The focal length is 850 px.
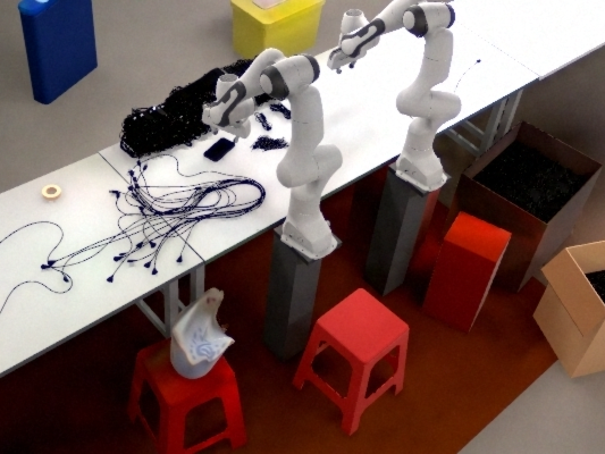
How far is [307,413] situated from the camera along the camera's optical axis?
353.4cm

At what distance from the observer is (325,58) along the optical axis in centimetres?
401.8

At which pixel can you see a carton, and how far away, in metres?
(471, 241), 3.608 metres

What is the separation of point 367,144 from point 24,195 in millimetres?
1406

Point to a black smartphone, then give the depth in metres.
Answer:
[216,150], 3.483 metres

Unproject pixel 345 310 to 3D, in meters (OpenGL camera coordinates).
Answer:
(0.171, -0.331, -3.355)

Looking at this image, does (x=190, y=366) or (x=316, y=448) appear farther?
(x=316, y=448)

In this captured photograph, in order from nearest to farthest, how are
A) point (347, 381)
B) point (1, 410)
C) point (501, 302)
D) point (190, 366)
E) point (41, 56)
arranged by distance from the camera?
point (190, 366), point (1, 410), point (347, 381), point (501, 302), point (41, 56)

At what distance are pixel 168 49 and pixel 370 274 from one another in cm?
210.0

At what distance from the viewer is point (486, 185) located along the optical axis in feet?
13.322

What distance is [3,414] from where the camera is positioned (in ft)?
11.149

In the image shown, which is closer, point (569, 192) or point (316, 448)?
point (316, 448)

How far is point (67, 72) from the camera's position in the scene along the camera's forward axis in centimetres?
474.5

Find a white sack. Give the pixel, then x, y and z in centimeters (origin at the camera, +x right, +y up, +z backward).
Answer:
(194, 361), at (-37.3, -46.5, -293.4)

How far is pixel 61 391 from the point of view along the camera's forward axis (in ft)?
11.472

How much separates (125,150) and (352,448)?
1.521m

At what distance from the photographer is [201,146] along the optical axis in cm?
350.4

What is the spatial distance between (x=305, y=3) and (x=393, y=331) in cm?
248.0

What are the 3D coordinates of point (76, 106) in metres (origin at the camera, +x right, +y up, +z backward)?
(-1.257, 0.673, -4.735)

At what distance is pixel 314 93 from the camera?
9.166ft

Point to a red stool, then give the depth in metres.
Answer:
(164, 383), 3.042 metres
